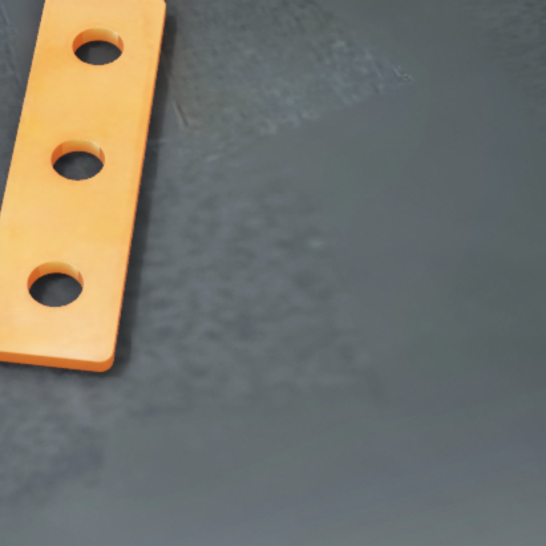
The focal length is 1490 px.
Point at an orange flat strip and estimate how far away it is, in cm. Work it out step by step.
Pixel: (104, 124)
Edge pixels: (9, 170), (139, 189)
Size in pixels = sqrt((139 - 9)^2 + (189 - 170)^2) = 131 px
Real size: about 3.1 cm
Distance from the camera = focal length * real size / size in pixels = 1490 * 3.1 / 131 = 35.3 cm
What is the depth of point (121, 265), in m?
0.33
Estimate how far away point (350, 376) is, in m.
0.32
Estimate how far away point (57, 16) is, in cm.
37.0
